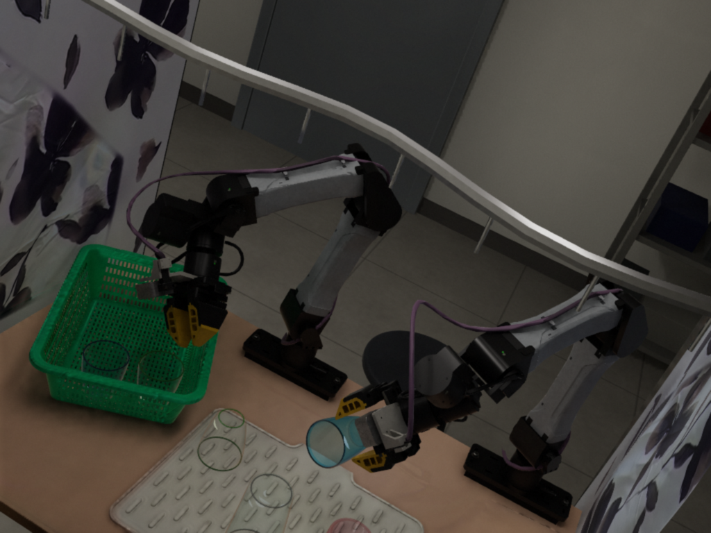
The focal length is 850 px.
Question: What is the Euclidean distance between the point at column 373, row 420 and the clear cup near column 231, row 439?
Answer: around 1.0 ft

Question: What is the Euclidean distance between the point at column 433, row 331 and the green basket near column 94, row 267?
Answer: around 6.0 ft

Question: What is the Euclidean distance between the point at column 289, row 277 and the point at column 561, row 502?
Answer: around 6.0 ft

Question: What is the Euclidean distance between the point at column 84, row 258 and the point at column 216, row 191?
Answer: around 1.2 ft

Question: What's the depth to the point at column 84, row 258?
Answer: around 5.0 ft

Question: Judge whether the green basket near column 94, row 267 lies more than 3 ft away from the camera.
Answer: yes

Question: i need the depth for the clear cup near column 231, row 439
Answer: around 4.3 ft

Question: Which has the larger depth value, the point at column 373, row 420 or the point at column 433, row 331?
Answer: the point at column 433, row 331

